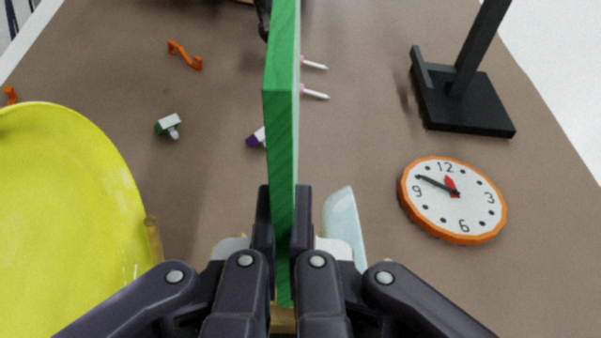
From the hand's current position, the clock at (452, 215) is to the right.
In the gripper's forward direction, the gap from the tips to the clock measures 26.3 cm.
